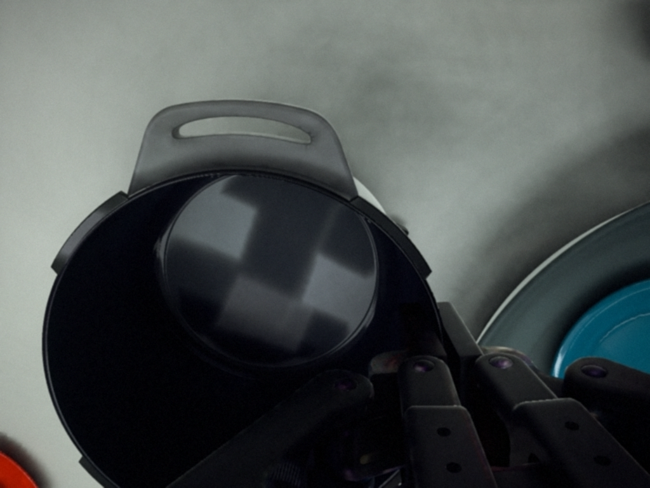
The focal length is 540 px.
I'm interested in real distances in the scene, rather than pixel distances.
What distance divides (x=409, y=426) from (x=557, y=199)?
16.8 cm

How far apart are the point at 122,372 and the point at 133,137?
0.094 meters

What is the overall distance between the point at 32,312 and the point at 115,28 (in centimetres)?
13.0

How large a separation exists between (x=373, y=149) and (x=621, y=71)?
103mm

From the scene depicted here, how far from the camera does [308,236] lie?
22.1 cm

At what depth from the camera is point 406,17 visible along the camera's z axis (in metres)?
0.209

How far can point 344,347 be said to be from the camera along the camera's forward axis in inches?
9.29

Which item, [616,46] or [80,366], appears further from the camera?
[616,46]

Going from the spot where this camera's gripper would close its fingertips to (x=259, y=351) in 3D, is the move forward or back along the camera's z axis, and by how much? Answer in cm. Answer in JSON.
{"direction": "forward", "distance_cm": 6.8}

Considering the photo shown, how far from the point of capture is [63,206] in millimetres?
229

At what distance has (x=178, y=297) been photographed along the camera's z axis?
23.0 centimetres

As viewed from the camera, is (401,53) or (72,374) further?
(401,53)

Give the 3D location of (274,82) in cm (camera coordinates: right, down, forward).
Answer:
(-2.0, -6.4, 21.6)

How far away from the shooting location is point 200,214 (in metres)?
0.219

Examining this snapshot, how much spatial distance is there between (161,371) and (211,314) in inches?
1.25

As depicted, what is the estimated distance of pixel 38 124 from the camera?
0.219 meters

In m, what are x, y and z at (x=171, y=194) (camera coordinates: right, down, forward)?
(-0.060, -0.019, 0.212)

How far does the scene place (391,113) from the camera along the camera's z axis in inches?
8.65

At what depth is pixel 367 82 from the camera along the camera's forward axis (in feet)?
0.709

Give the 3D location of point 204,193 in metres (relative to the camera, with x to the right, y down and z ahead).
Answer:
(-0.048, -0.020, 0.216)

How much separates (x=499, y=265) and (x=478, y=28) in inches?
3.91

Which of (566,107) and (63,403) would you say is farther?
(566,107)

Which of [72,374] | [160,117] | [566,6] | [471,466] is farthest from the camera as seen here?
[566,6]

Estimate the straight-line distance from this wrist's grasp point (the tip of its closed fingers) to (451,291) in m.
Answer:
0.079

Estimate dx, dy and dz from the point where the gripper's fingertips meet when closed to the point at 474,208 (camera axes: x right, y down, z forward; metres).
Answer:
(0.033, -0.043, 0.063)

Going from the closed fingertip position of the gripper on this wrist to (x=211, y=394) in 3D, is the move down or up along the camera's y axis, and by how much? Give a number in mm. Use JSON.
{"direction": "down", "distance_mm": 35}

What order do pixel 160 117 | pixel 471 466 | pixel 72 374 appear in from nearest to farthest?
pixel 471 466, pixel 160 117, pixel 72 374
